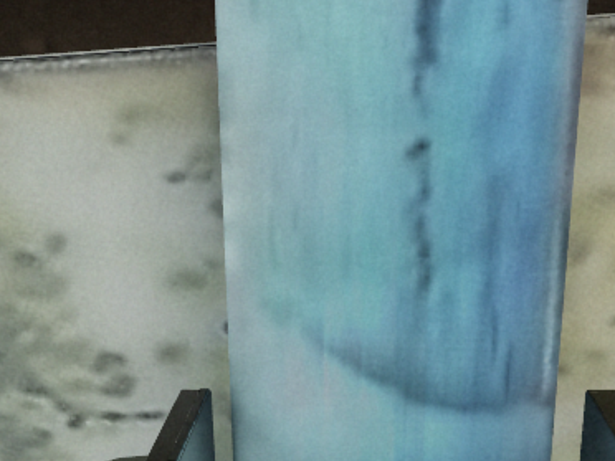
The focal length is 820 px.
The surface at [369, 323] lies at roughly 18.1cm from the camera.
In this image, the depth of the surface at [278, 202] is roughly 17.5cm.
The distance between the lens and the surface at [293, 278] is 17.9cm.
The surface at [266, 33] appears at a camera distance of 16.7cm.
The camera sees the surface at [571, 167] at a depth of 16.9cm.
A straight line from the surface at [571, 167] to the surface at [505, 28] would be 3.2cm long.
